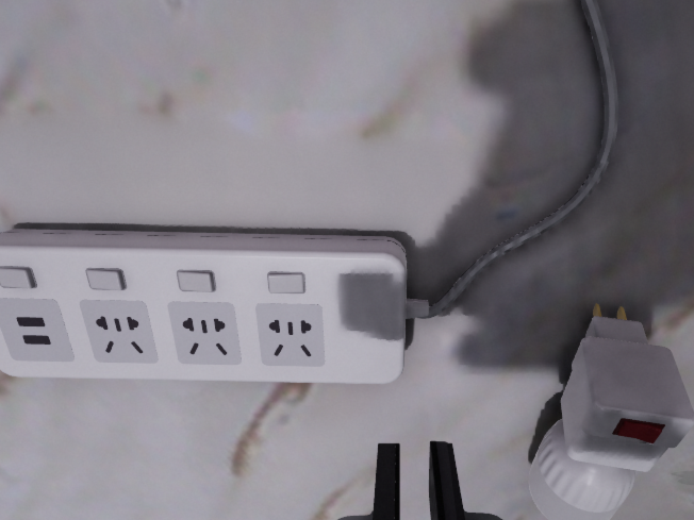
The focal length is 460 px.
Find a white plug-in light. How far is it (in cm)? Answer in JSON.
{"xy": [628, 405], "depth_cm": 19.0}
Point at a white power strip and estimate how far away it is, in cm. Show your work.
Pixel: (207, 308)
Endpoints: (190, 380), (193, 232)
Span in pixels = √((193 − 190)² + (380 − 232)²) = 148 px
Physical span ≈ 7.5 cm
Depth = focal length × physical span / span in pixels = 460 × 7.5 / 148 = 23.3 cm
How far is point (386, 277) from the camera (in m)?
0.213
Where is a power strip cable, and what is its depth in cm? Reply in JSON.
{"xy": [600, 33], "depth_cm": 19.5}
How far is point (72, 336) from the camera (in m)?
0.226
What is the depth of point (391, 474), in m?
0.130
